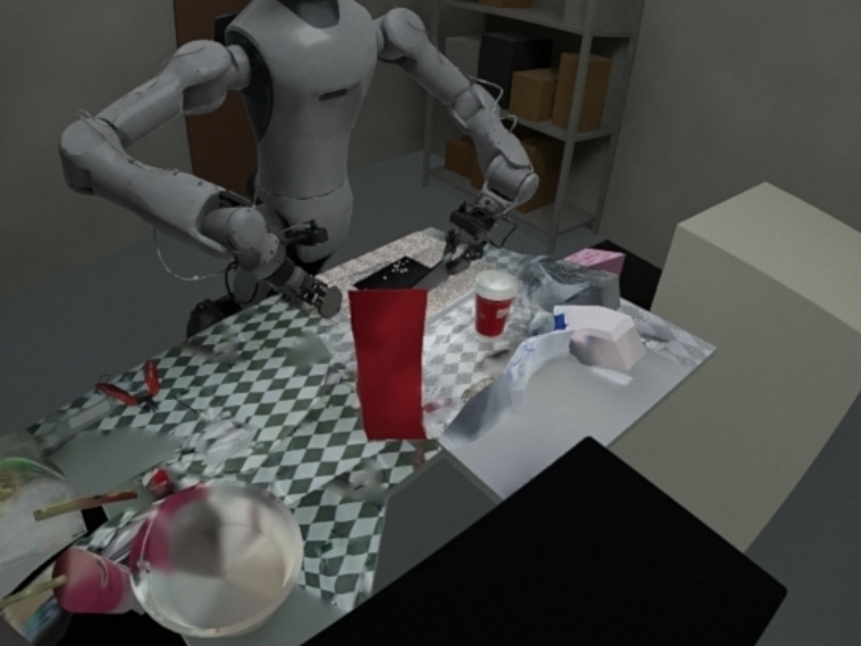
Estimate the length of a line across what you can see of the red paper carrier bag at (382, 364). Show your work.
True size ≈ 10.2 cm
Edge pixels: (357, 365), (421, 364)
Size in the image = √((421 − 357)² + (365 − 364)²) = 64 px
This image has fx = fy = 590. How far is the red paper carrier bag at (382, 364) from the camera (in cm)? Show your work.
Depth = focal length × true size ÷ size in the image = 590 × 10.2 ÷ 64 = 94.0 cm
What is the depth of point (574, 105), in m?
2.408
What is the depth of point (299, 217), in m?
1.305
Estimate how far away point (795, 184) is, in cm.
218.3
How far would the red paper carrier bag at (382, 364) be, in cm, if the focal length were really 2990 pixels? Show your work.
Depth = focal length × true size ÷ size in the image = 2990 × 10.2 ÷ 64 = 476.5 cm
